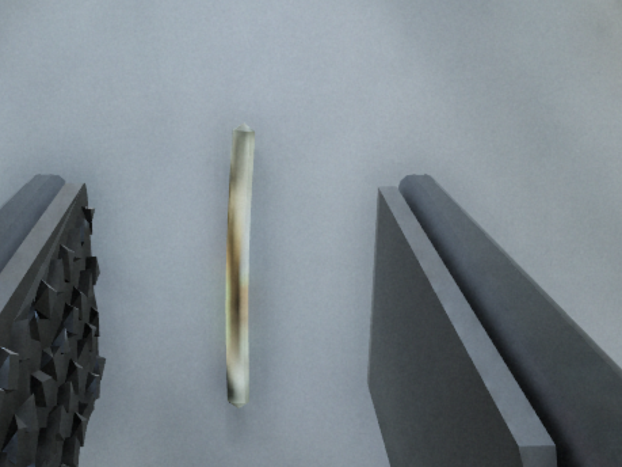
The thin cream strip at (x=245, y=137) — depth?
The thin cream strip at (x=245, y=137) sits about 11.7 cm away.
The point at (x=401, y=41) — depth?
The point at (x=401, y=41) sits about 12.1 cm away.
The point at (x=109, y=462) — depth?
The point at (x=109, y=462) sits about 12.4 cm away.
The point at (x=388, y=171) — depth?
The point at (x=388, y=171) sits about 12.3 cm away.
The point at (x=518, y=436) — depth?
The point at (x=518, y=436) sits about 4.4 cm away.
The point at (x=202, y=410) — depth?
The point at (x=202, y=410) sits about 12.5 cm away.
